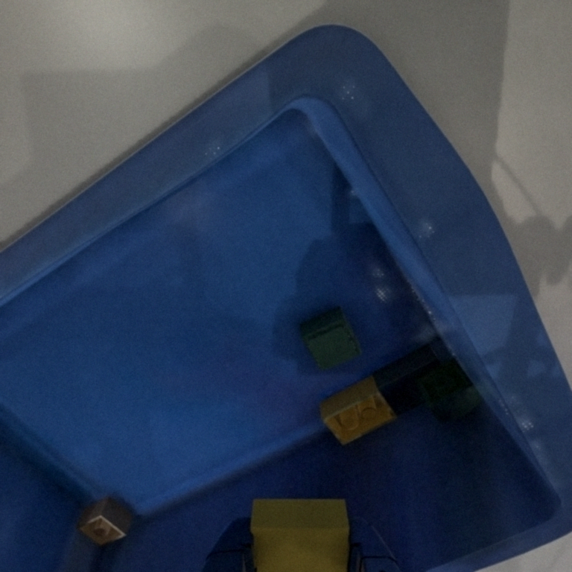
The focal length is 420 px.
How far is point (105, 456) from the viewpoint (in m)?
0.178

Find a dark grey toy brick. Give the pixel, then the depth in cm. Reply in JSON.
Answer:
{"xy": [405, 398], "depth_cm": 15.5}

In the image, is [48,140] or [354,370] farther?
[354,370]

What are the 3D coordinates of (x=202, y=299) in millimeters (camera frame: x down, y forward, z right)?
(5, 148, -29)

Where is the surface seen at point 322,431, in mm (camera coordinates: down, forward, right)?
(60, 174, 15)

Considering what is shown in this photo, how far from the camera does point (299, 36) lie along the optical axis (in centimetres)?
6.2

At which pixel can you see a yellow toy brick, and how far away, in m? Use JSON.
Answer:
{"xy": [348, 418], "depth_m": 0.165}

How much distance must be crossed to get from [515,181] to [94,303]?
0.145 metres

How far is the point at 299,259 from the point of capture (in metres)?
0.142

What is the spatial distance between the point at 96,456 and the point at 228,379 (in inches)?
2.75

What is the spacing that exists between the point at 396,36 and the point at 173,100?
2.56 inches

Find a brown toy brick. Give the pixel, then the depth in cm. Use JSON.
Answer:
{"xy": [100, 517], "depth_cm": 18.0}

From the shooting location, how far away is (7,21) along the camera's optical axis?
114mm

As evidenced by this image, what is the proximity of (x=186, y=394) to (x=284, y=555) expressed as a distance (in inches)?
2.99

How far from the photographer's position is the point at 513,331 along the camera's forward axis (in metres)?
0.084

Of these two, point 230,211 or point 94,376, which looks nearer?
point 230,211

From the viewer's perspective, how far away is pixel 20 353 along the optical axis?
15.6 cm

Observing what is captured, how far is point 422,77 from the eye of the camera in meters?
0.121

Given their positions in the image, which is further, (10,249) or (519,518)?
(519,518)

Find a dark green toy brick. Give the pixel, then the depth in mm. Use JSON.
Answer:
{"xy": [447, 379], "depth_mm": 144}

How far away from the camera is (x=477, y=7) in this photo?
114 mm
